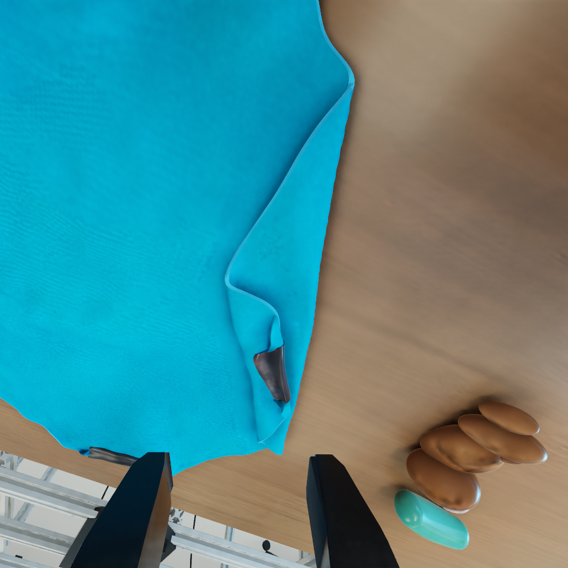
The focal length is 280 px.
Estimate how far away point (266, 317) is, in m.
0.14
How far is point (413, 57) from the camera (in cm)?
9.5
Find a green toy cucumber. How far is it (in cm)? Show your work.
Pixel: (442, 532)
Opposite edges: (393, 500), (468, 543)
Size in pixels = √((468 − 393)² + (543 − 500)²) = 86 px
Actual size ≈ 6.6 cm
Distance = focal length × actual size ÷ size in pixels = 280 × 6.6 ÷ 86 = 21.5 cm
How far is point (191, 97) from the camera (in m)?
0.10
